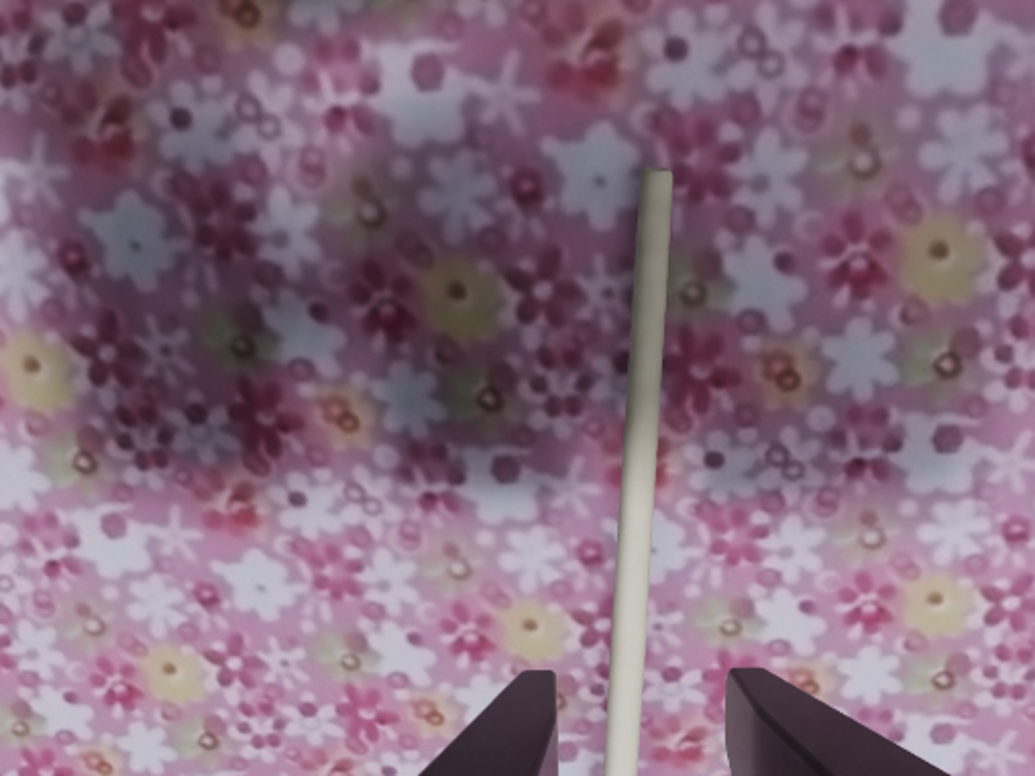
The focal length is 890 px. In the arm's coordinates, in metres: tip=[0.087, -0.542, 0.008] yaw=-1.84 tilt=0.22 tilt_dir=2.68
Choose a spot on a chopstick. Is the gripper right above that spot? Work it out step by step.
Chopstick: pixel (638, 575)
Going straight down, the gripper lands at: (623, 523)
Error right in the picture ≈ 0.003 m
Error up in the picture ≈ -0.010 m
Picture right, in the arm's axes = (cos(yaw), sin(yaw)) = (cos(-1.84), sin(-1.84)) = (-0.266, -0.964)
Picture up, in the arm's axes = (-sin(yaw), cos(yaw)) = (0.964, -0.266)
Move = error right × picture right + error up × picture up = 0.003 × (-0.266, -0.964) + (-0.010) × (0.964, -0.266) = (-0.010, 0.000) m
New position = tip + move = (0.087, -0.542) + (-0.010, 0.000) = (0.077, -0.542) m
Length of the move = √((-0.010)² + 0.000²) = 0.010 m
Lined up (within 0.02 m)? 0.010 < 0.02, so yes
